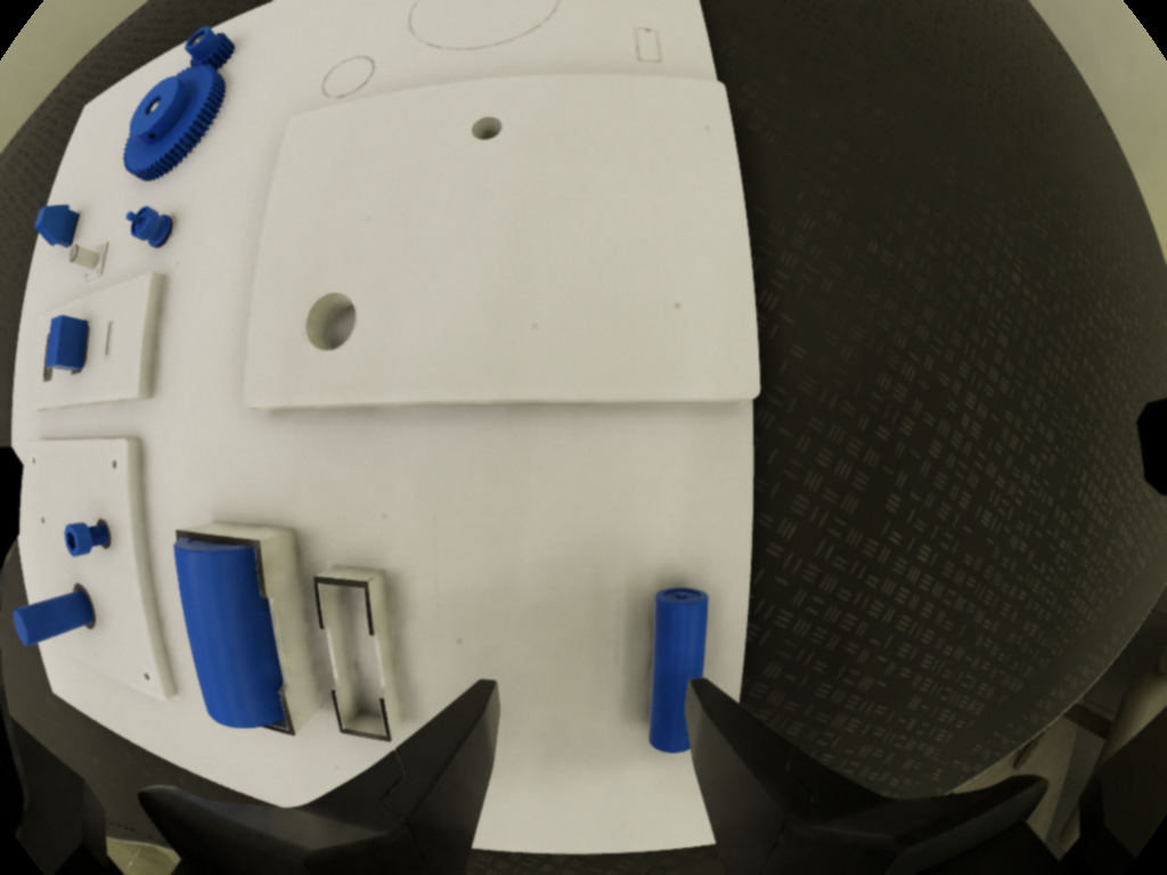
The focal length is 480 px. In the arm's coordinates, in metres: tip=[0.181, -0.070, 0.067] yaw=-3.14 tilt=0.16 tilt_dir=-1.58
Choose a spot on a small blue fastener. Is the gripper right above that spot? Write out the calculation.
Small blue fastener: pixel (84, 537)
Going straight down, the gripper lands at: (590, 645)
Gap right in the image: about -0.195 m
Gap up in the image: about 0.022 m
Image right, in the arm's axes = (cos(yaw), sin(yaw)) = (cos(-3.14), sin(-3.14)) = (-1.000, -0.002)
Image up, in the arm's axes = (-sin(yaw), cos(yaw)) = (0.002, -1.000)
Move = gap right * image right + gap up * image up = -0.195 * (-1.000, -0.002) + 0.022 * (0.002, -1.000) = (0.195, -0.022) m
New position = tip + move = (0.181, -0.070) + (0.195, -0.022) = (0.376, -0.092) m
Distance to move = sqrt(0.195^2 + (-0.022)^2) = 0.196 m
Lined up (within 0.02 m)? 0.196 >= 0.02, so no
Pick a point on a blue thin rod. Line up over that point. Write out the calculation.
Blue thin rod: pixel (671, 612)
Going straight down, the gripper lands at: (590, 645)
Gap right in the image: about 0.021 m
Gap up in the image: about 0.015 m
Image right, in the arm's axes = (cos(yaw), sin(yaw)) = (cos(-3.14), sin(-3.14)) = (-1.000, -0.002)
Image up, in the arm's axes = (-sin(yaw), cos(yaw)) = (0.002, -1.000)
Move = gap right * image right + gap up * image up = 0.021 * (-1.000, -0.002) + 0.015 * (0.002, -1.000) = (-0.021, -0.015) m
New position = tip + move = (0.181, -0.070) + (-0.021, -0.015) = (0.160, -0.085) m
Distance to move = sqrt((-0.021)^2 + (-0.015)^2) = 0.026 m
Lined up already (within 0.02 m)? 0.026 >= 0.02, so no
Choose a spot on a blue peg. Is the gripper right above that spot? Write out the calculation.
Blue peg: pixel (74, 608)
Going straight down, the gripper lands at: (590, 645)
Gap right in the image: about -0.224 m
Gap up in the image: about -0.015 m (as if seen from straight overhead; perspective puts the point's pixel above the landing spot)
Image right, in the arm's axes = (cos(yaw), sin(yaw)) = (cos(-3.14), sin(-3.14)) = (-1.000, -0.002)
Image up, in the arm's axes = (-sin(yaw), cos(yaw)) = (0.002, -1.000)
Move = gap right * image right + gap up * image up = -0.224 * (-1.000, -0.002) + (-0.015) * (0.002, -1.000) = (0.224, 0.015) m
New position = tip + move = (0.181, -0.070) + (0.224, 0.015) = (0.405, -0.055) m
Distance to move = sqrt(0.224^2 + 0.015^2) = 0.225 m
Lined up (within 0.02 m)? 0.225 >= 0.02, so no
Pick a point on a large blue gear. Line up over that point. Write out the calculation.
Large blue gear: pixel (185, 122)
Going straight down, the gripper lands at: (590, 645)
Gap right in the image: about -0.177 m
Gap up in the image: about 0.198 m
Image right, in the arm's axes = (cos(yaw), sin(yaw)) = (cos(-3.14), sin(-3.14)) = (-1.000, -0.002)
Image up, in the arm's axes = (-sin(yaw), cos(yaw)) = (0.002, -1.000)
Move = gap right * image right + gap up * image up = -0.177 * (-1.000, -0.002) + 0.198 * (0.002, -1.000) = (0.177, -0.198) m
New position = tip + move = (0.181, -0.070) + (0.177, -0.198) = (0.358, -0.268) m
Distance to move = sqrt(0.177^2 + (-0.198)^2) = 0.266 m
Lined up already (within 0.02 m)? 0.266 >= 0.02, so no
